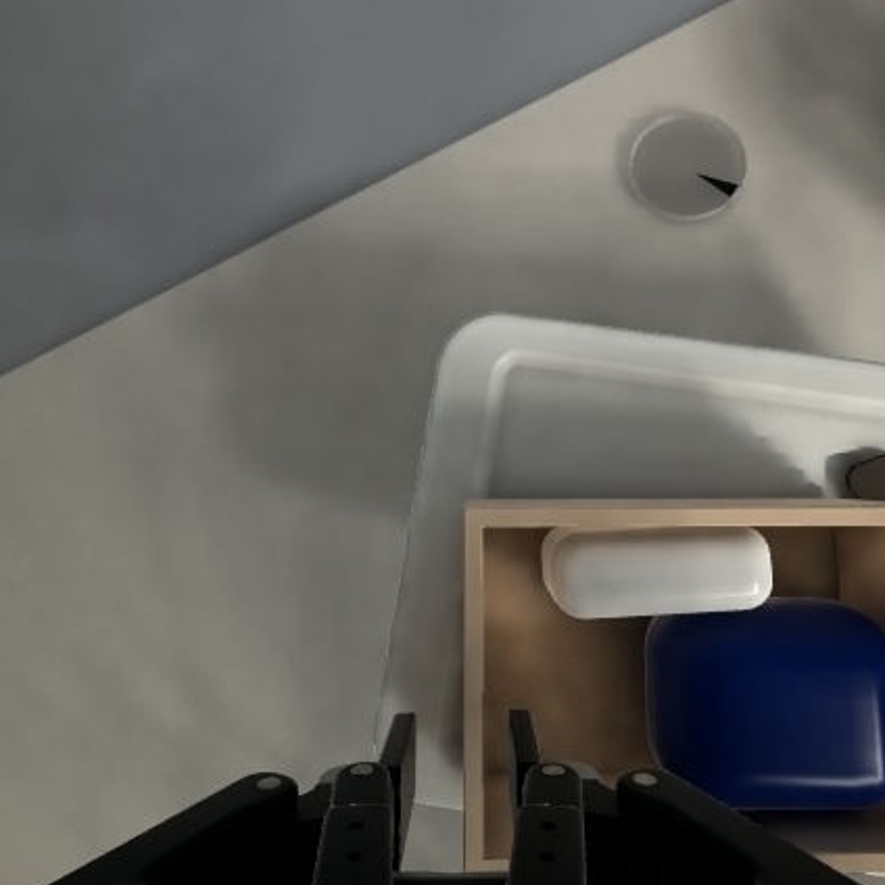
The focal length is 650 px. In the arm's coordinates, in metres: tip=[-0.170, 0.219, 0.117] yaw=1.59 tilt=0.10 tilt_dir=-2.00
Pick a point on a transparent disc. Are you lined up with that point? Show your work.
Transparent disc: pixel (685, 147)
Spot straight below the gripper: (473, 715)
Error right in the picture ≈ 0.122 m
Error up in the picture ≈ 0.299 m
Picture right, in the arm's axes = (cos(yaw), sin(yaw)) = (cos(1.59), sin(1.59)) = (-0.019, 1.000)
Picture up, in the arm's axes = (-sin(yaw), cos(yaw)) = (-1.000, -0.019)
Move = error right * picture right + error up * picture up = 0.122 * (-0.019, 1.000) + 0.299 * (-1.000, -0.019) = (-0.301, 0.116) m
Target = tip + move = (-0.170, 0.219) + (-0.301, 0.116) = (-0.471, 0.335) m
Distance to move = sqrt((-0.301)^2 + 0.116^2) = 0.323 m
Lined up (within 0.02 m)? 0.323 >= 0.02, so no
